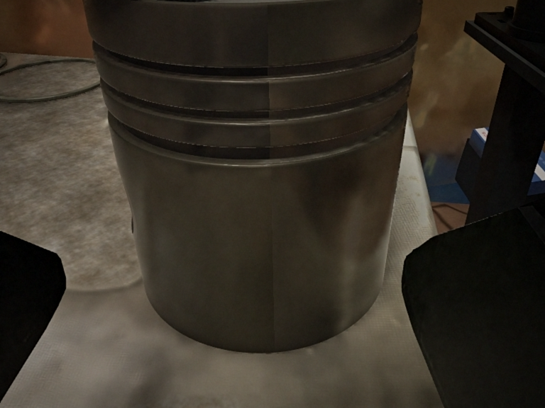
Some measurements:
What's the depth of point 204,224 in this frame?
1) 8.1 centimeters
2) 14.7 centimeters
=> 2
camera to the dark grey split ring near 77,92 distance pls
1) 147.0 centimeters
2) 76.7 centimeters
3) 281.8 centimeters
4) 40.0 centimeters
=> 4
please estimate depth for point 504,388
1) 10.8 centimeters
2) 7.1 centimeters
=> 2
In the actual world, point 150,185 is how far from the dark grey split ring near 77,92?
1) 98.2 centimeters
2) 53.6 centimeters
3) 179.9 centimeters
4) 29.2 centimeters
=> 4
